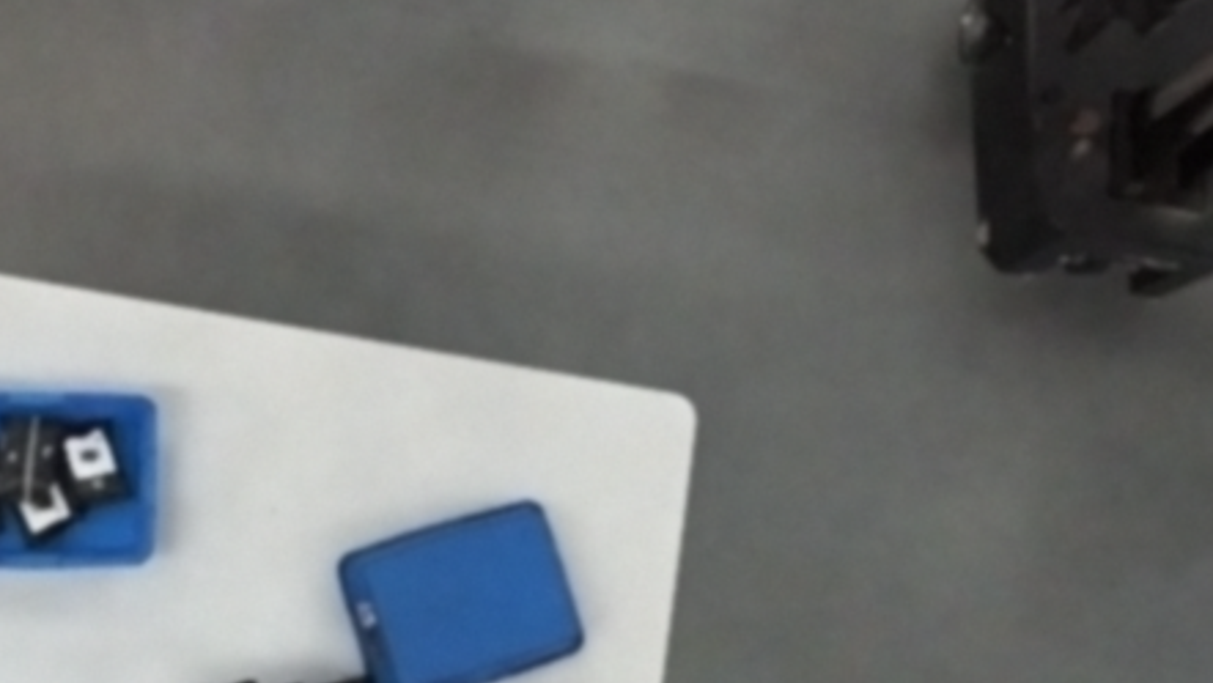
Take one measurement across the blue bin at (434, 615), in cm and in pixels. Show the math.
Actual span ≈ 30.9 cm
Edges: (356, 638), (565, 569)
Span in pixels = √((565 − 356)² + (638 − 569)²) = 220 px
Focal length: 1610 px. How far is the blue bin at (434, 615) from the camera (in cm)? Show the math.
Distance from the camera = focal length × actual span / span in pixels = 1610 × 30.9 / 220 = 226.1 cm
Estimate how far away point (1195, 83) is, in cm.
297.9
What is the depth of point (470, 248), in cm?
324.6
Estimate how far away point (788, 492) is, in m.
3.29
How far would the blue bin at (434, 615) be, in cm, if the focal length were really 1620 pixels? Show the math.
Distance from the camera = focal length × actual span / span in pixels = 1620 × 30.9 / 220 = 227.5 cm
